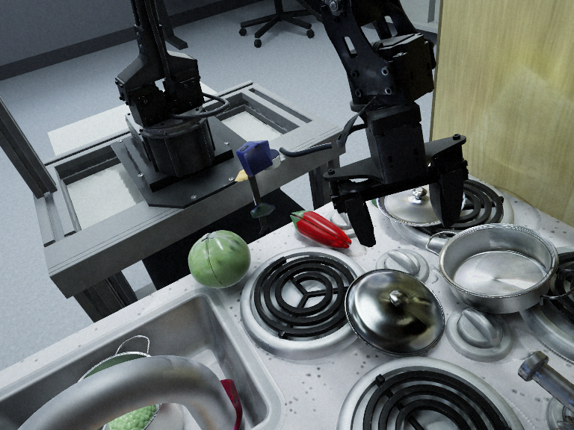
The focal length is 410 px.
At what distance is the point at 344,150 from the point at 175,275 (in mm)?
333

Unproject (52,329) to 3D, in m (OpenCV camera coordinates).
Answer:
(-0.660, 0.323, 1.144)

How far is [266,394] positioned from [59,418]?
224 millimetres

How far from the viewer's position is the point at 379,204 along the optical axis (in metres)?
0.469

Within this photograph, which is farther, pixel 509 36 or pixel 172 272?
pixel 172 272

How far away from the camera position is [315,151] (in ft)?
1.877

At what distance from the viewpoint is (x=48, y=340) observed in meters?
1.116

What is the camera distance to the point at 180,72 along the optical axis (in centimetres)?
51.1

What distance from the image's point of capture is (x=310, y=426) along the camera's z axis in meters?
0.317

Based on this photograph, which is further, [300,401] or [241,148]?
[241,148]

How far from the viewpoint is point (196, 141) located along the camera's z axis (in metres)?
0.529

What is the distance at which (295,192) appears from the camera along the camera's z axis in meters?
1.457

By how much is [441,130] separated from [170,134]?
0.349 metres

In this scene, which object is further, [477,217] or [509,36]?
[477,217]

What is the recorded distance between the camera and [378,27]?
0.266m

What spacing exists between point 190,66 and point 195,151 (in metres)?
0.107

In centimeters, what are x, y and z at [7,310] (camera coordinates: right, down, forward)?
(-84.5, 28.9, 123.1)
